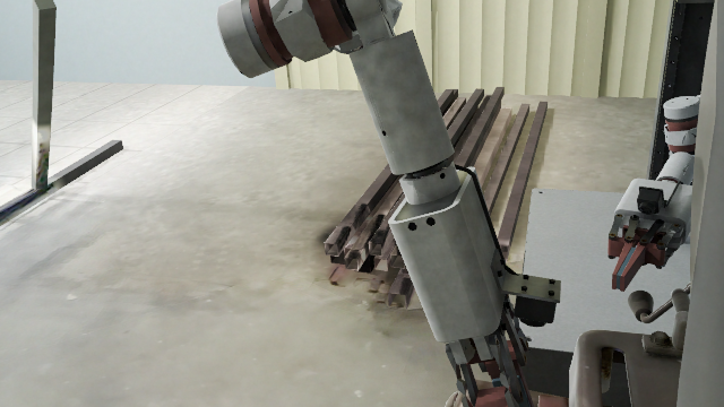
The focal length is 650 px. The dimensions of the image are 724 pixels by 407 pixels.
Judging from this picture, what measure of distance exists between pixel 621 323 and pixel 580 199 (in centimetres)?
43.7

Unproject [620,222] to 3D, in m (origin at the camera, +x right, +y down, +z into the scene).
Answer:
(0.314, 0.023, 0.790)

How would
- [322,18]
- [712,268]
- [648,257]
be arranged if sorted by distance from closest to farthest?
1. [712,268]
2. [322,18]
3. [648,257]

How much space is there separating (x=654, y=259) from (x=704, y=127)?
0.431 m

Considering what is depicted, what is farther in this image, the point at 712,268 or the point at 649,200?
the point at 649,200

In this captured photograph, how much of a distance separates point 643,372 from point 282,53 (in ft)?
1.441

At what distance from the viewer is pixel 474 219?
389 mm

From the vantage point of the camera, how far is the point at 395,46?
0.363 meters

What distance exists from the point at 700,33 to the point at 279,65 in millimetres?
953

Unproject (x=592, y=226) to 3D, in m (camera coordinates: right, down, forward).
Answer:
(0.442, 0.045, 1.250)

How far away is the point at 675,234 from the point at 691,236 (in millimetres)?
436

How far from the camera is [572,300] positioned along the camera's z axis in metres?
1.034

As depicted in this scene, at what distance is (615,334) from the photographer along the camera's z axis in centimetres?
65.3

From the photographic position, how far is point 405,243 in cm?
37.2

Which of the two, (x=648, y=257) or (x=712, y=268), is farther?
(x=648, y=257)

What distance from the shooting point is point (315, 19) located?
359mm

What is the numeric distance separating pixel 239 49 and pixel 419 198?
13.6 cm

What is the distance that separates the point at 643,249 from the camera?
29.22 inches

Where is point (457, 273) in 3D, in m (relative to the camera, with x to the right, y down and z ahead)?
(0.054, 0.039, 0.369)

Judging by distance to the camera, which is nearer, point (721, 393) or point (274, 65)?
point (721, 393)

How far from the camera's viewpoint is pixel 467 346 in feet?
1.311

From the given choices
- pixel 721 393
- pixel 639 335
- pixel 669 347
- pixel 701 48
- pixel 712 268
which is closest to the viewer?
pixel 721 393

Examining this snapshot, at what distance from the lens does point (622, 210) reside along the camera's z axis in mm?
806
